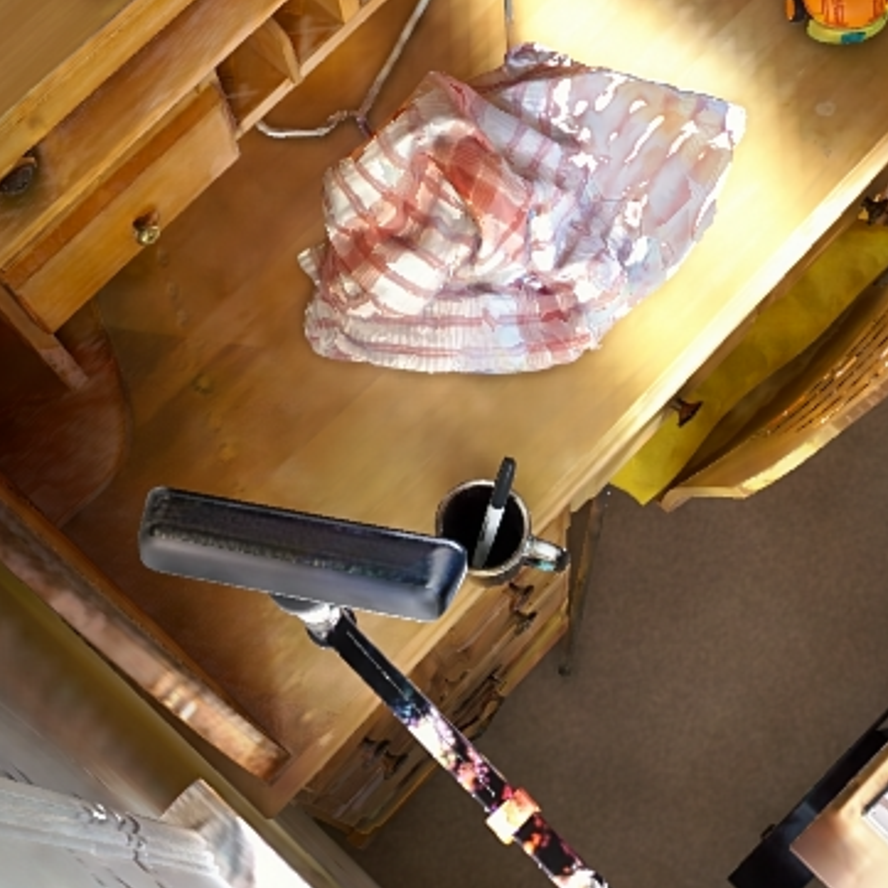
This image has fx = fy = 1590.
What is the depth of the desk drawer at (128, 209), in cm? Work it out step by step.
True size ≈ 20.3 cm
Endpoints: (22, 305), (228, 121)
Size in pixels = √((228 − 22)² + (305 − 121)²) = 276 px
Distance from the camera = focal length × true size ÷ size in pixels = 1590 × 20.3 ÷ 276 = 116.9 cm
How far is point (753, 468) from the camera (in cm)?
130.6
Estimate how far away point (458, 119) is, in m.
1.24
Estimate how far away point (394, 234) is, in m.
1.28
